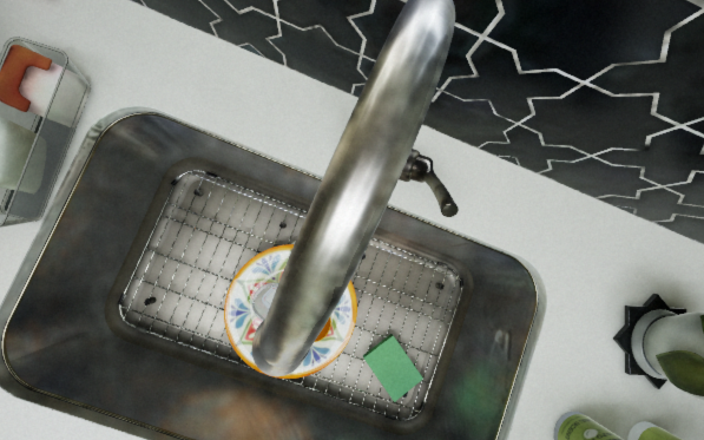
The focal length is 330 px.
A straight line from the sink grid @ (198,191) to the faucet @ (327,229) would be 65 cm long.
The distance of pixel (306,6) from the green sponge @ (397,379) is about 66 cm.
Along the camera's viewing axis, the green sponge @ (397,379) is 67 cm out.
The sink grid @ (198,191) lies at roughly 68 cm from the camera.
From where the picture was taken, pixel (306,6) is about 35 cm away.
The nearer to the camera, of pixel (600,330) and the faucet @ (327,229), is the faucet @ (327,229).
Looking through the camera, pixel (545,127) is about 40 cm away.
